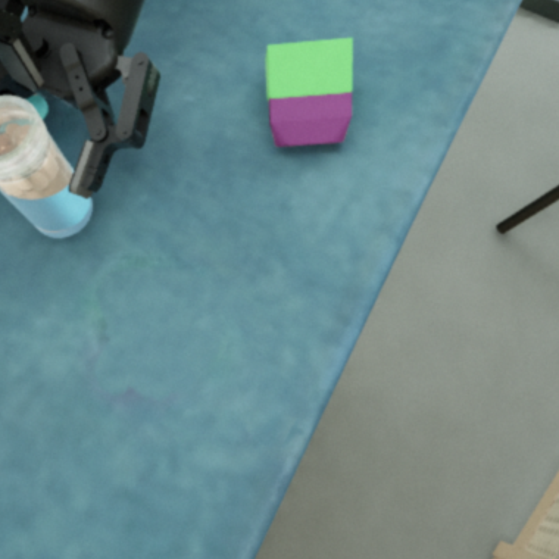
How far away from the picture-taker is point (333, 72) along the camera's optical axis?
368mm

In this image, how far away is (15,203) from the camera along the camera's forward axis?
316 millimetres

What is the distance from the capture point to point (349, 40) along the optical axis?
0.362 metres

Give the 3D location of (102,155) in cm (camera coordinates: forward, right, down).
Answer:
(31.4, -12.3, -8.6)

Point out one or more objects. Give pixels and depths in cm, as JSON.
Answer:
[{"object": "purple brick", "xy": [327, 112], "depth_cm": 37.6}, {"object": "jar", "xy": [49, 196], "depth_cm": 31.6}]

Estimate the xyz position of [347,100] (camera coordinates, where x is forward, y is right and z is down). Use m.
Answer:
(0.375, 0.050, -0.137)

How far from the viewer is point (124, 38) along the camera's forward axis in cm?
32.2

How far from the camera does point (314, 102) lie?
374mm

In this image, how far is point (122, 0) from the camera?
0.308m

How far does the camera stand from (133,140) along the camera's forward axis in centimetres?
31.4

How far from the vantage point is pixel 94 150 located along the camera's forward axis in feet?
1.030
